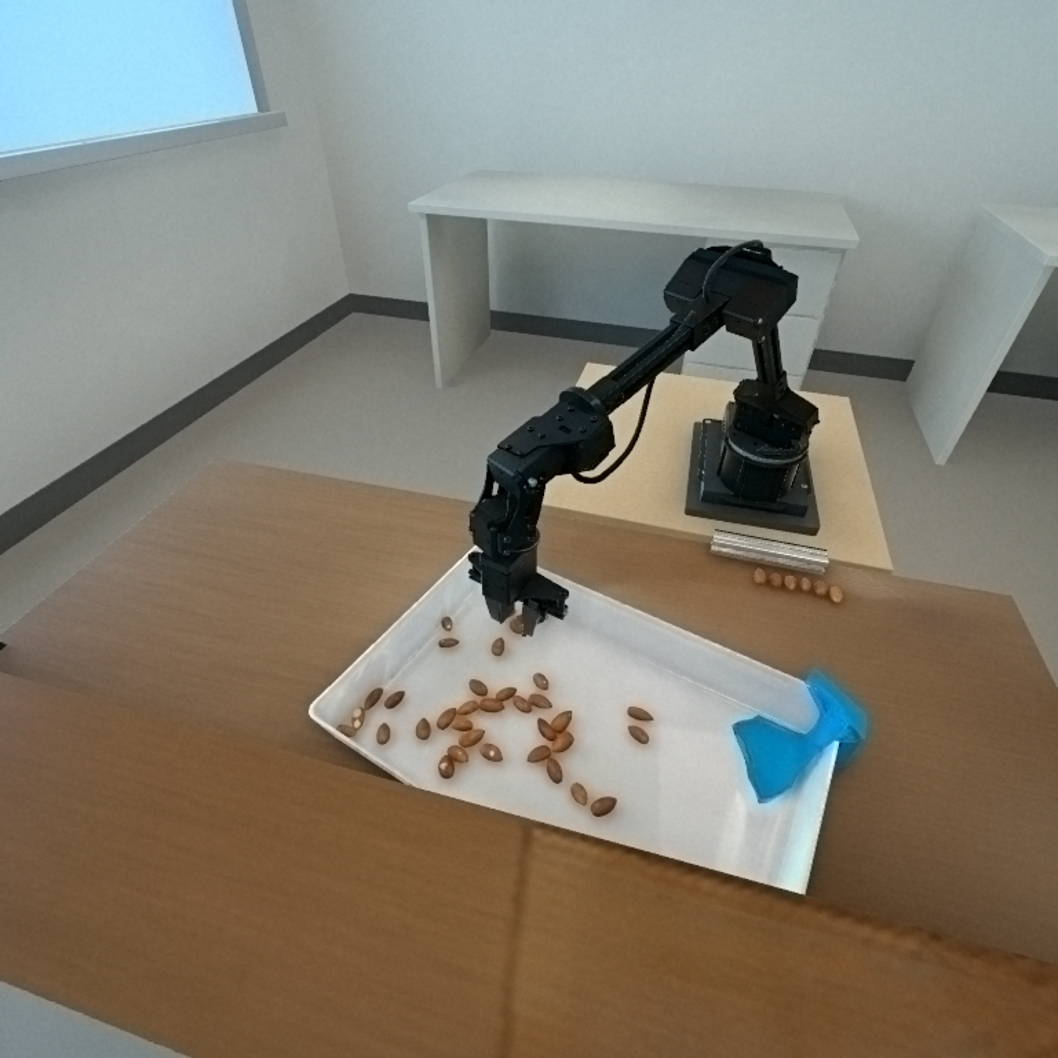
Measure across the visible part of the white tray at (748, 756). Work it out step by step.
True size ≈ 38.5 cm
Opposite edges: (377, 640), (825, 806)
Size in pixels = √((825 - 377)² + (806 - 640)²) = 478 px
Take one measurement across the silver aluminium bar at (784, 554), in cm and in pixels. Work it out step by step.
True size ≈ 12.4 cm
Opposite edges: (712, 540), (828, 563)
Size in pixels = √((828 - 712)² + (563 - 540)²) = 118 px
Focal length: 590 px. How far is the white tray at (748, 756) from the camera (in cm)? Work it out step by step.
Depth = focal length × true size / size in pixels = 590 × 38.5 / 478 = 47.5 cm
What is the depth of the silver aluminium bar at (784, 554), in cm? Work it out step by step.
Depth = focal length × true size / size in pixels = 590 × 12.4 / 118 = 62.0 cm
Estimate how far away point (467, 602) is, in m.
0.614
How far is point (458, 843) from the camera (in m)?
0.322
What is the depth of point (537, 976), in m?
0.277
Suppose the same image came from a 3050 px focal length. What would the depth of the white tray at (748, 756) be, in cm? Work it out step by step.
Depth = focal length × true size / size in pixels = 3050 × 38.5 / 478 = 245.7 cm
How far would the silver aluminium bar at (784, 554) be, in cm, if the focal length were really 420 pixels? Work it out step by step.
Depth = focal length × true size / size in pixels = 420 × 12.4 / 118 = 44.1 cm
